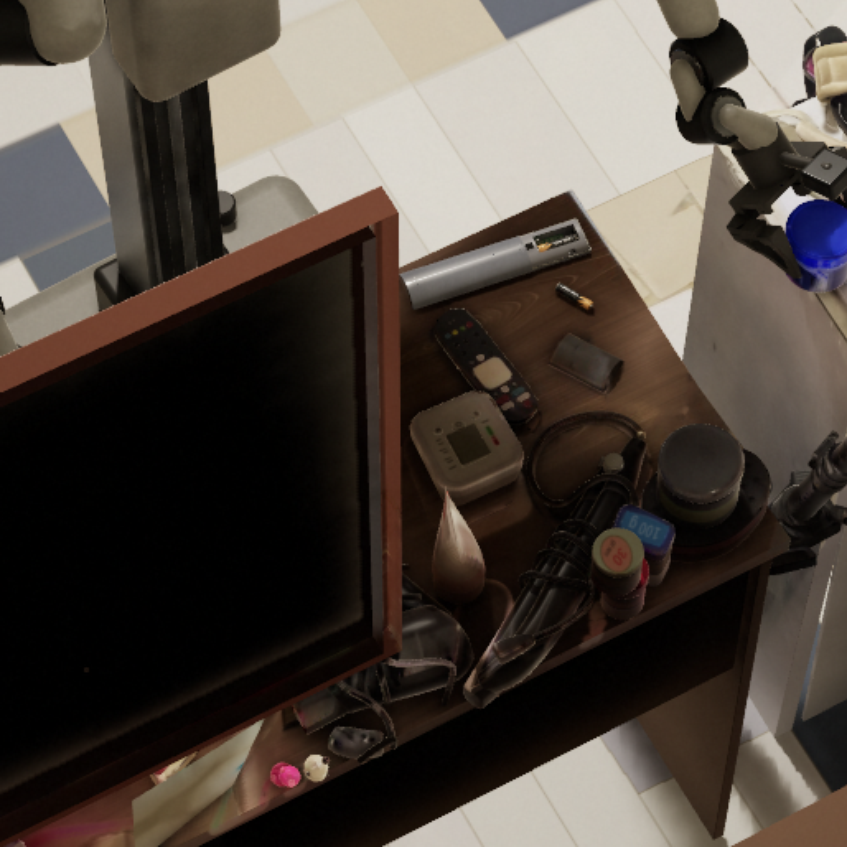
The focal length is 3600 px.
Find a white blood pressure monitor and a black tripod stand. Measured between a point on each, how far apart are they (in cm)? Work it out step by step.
White blood pressure monitor: pixel (473, 424), depth ~ 372.6 cm
Black tripod stand: pixel (818, 521), depth ~ 386.7 cm
Gap in the image plane ~ 37.9 cm
Depth gap = 386.7 - 372.6 = 14.1 cm
Total distance = sqrt(gap in the image plane**2 + depth gap**2) = sqrt(37.9**2 + 14.1**2) = 40.4 cm
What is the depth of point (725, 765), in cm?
420.2
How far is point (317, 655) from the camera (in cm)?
337.5
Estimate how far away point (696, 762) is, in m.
4.31
